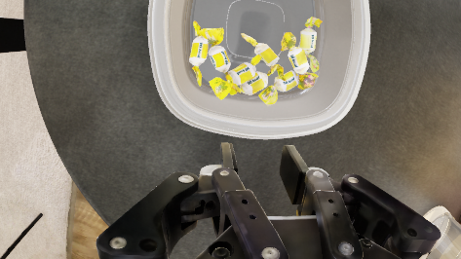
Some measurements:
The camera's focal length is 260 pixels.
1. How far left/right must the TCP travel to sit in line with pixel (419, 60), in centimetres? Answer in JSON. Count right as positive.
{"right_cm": 22.5}
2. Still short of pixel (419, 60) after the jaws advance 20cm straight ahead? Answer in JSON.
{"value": false}
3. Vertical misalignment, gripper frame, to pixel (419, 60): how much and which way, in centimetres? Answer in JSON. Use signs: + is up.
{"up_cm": 7.3}
